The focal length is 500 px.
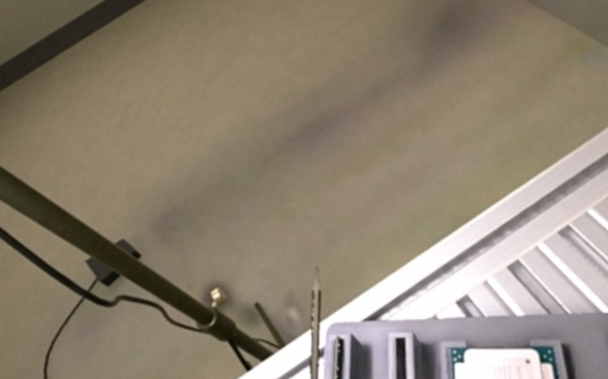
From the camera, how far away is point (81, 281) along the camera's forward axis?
57.86 inches

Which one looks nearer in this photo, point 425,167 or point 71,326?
point 425,167

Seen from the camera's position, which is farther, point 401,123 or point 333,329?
point 401,123

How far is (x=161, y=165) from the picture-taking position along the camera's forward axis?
5.304 feet

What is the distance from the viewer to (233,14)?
1943 mm

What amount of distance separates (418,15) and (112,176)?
112.6 cm

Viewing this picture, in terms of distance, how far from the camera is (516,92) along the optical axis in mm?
1286

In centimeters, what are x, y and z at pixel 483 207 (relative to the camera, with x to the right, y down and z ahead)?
(41.8, 4.3, 114.9)

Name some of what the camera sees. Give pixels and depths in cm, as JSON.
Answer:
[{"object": "ram stick", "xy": [314, 348], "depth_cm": 14.8}]

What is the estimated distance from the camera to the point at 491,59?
4.512ft

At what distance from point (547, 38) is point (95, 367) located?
4.857ft

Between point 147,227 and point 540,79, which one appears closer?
point 540,79

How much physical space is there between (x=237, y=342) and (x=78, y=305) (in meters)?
0.979

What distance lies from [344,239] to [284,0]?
1070mm

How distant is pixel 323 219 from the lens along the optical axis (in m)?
1.288

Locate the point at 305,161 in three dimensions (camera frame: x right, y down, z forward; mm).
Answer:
(4, -81, 1415)

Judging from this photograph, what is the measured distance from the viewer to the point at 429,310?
1.036 feet

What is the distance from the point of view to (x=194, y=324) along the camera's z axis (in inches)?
49.63
